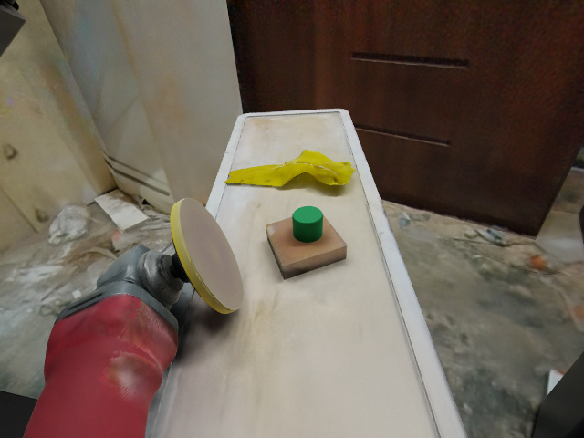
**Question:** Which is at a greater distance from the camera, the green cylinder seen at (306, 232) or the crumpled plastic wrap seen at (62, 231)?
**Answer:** The crumpled plastic wrap.

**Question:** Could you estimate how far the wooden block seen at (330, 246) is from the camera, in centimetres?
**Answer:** 32.0 cm.

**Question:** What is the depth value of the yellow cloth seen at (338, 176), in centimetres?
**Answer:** 42.6 cm.

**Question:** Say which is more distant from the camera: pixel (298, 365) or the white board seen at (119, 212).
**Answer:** The white board seen at (119, 212).

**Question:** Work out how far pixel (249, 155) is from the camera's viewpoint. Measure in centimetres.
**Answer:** 52.2 cm.

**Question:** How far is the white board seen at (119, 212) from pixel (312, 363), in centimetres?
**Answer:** 157.9 cm.

